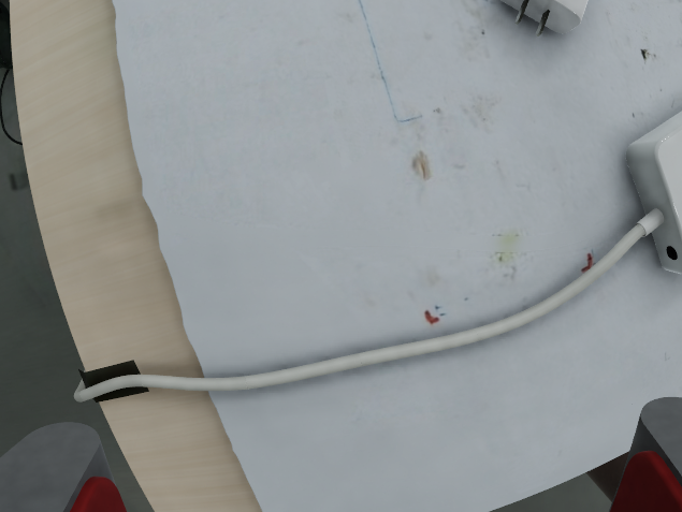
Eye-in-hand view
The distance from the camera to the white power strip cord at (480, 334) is 8.6 inches.
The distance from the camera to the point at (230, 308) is 8.8 inches.
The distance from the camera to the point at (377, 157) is 8.4 inches.
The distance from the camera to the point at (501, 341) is 9.0 inches.
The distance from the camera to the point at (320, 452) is 9.3 inches.
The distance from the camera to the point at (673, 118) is 8.0 inches.
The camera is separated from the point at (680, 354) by 9.3 inches.
